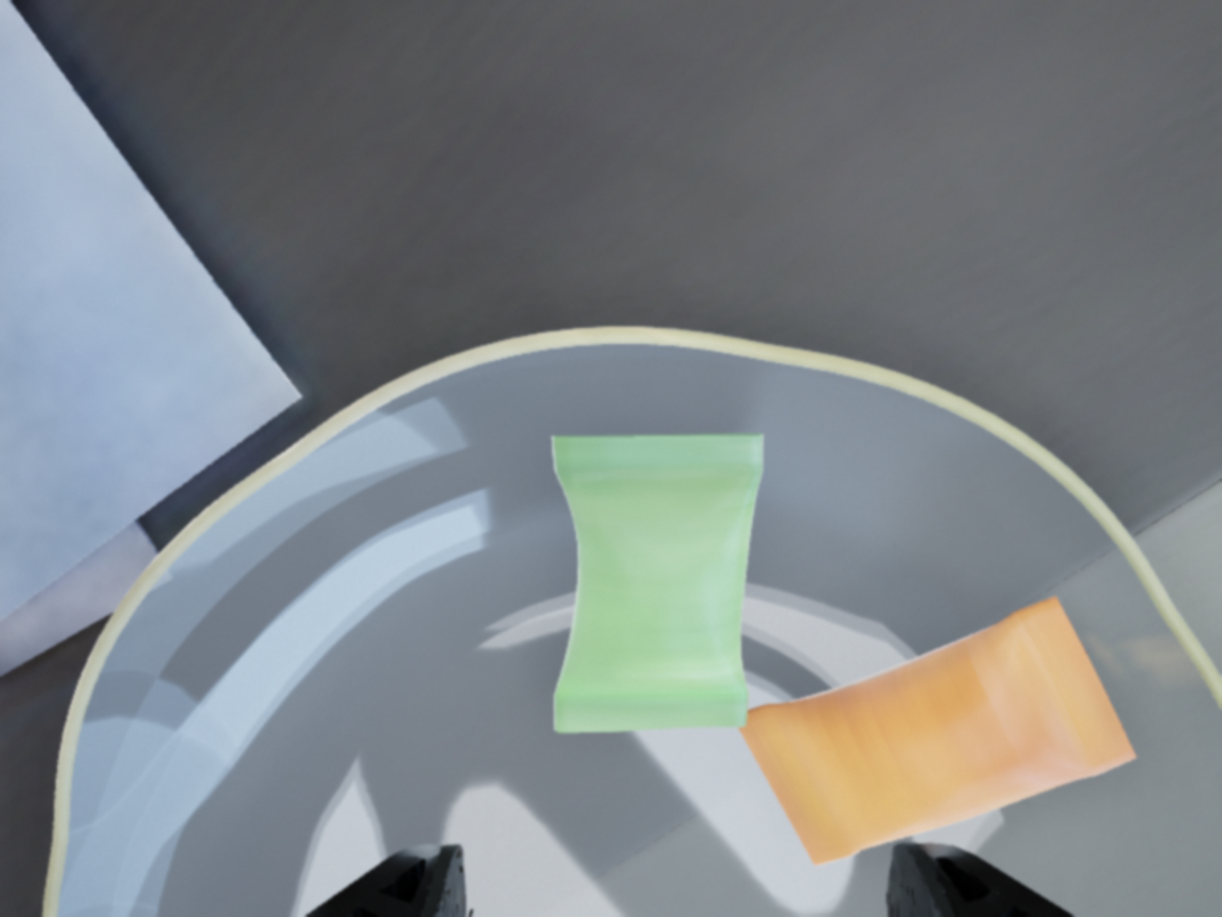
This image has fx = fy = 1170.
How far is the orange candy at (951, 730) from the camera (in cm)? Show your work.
Real size: about 4.7 cm
Opposite edges: (776, 796), (1097, 677)
Size in pixels = sqrt((1097 - 776)^2 + (796 - 677)^2) = 342 px
Distance from the camera = focal length * real size / size in pixels = 1170 * 4.7 / 342 = 16.1 cm
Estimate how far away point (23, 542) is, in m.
0.164
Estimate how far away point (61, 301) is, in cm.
15.8
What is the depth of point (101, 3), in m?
0.155
